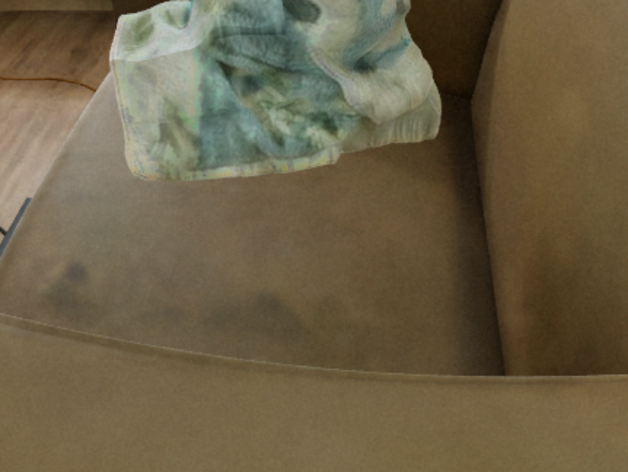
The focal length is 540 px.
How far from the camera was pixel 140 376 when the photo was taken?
182 mm

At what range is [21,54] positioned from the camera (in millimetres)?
1561

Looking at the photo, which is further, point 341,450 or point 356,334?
point 356,334

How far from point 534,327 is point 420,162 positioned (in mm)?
263

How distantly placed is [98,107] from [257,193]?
0.256m

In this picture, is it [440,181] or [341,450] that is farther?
[440,181]

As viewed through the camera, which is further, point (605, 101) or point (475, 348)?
point (475, 348)

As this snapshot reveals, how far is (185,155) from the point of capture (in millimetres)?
358

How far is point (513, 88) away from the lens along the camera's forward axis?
48.8 cm

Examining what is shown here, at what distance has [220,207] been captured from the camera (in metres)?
0.526

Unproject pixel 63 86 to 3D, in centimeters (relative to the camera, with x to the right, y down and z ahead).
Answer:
(-75.0, -41.1, 144.6)

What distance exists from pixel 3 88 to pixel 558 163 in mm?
1615

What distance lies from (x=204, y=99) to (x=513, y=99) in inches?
11.82

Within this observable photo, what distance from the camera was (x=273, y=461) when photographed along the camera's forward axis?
0.539 ft

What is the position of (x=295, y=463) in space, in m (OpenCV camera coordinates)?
(-0.008, 0.073, 0.164)

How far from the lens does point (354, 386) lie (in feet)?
0.597

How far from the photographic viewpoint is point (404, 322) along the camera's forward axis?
18.49 inches

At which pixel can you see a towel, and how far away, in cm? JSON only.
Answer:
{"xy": [340, 69], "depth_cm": 35.0}
